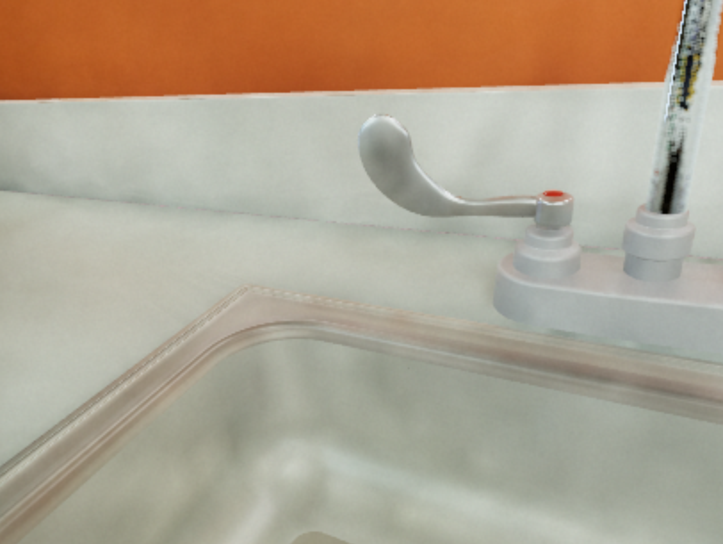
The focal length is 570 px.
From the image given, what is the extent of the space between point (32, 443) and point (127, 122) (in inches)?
14.44

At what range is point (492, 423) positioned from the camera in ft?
0.993

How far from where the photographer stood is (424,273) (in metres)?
0.380

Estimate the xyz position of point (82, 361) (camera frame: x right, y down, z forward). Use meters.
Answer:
(-0.158, 0.050, 0.306)

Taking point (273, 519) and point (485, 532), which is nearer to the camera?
point (485, 532)

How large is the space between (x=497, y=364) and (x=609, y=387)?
0.050m

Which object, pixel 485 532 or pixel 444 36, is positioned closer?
pixel 485 532

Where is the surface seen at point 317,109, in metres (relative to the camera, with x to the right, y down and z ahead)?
(-0.036, -0.126, 0.441)

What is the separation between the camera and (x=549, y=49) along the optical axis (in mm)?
377

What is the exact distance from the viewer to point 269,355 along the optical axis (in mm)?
336

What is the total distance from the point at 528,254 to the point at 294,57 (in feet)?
0.837

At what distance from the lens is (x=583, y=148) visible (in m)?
0.377

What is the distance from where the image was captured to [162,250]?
0.448m

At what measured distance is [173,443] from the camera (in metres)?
0.286

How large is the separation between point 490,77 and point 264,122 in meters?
0.181

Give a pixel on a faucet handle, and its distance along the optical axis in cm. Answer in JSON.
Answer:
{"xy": [408, 193], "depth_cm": 32.2}

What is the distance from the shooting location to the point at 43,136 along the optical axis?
0.585m

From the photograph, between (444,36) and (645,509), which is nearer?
(645,509)
